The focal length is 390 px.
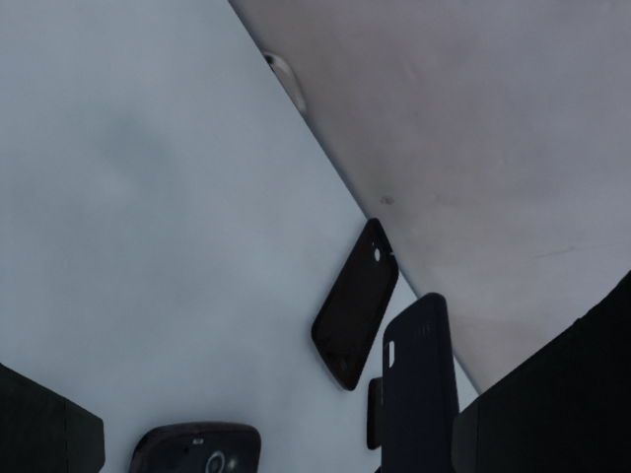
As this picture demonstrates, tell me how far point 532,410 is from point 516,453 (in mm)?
11

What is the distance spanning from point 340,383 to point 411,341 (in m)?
0.093

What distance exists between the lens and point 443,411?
0.160 metres

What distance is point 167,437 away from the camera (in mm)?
157

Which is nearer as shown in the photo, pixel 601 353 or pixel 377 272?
pixel 601 353

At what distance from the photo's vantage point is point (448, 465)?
14.6 centimetres

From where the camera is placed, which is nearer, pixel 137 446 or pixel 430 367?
pixel 137 446

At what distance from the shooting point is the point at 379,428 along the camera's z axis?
0.314 metres

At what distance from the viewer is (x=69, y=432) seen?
8.3 centimetres

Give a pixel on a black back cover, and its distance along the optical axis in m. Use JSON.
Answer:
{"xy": [344, 318], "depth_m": 0.291}

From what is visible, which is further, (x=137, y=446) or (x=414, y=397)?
(x=414, y=397)

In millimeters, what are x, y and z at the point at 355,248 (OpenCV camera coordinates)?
(31, 10, 304)

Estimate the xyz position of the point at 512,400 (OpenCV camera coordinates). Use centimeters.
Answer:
(3.5, 2.9, 7.0)

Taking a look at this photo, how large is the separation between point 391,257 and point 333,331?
11.1 cm

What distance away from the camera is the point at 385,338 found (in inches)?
8.94

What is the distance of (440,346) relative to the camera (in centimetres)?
17.9

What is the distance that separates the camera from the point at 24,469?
71 millimetres

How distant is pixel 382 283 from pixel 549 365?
0.946ft
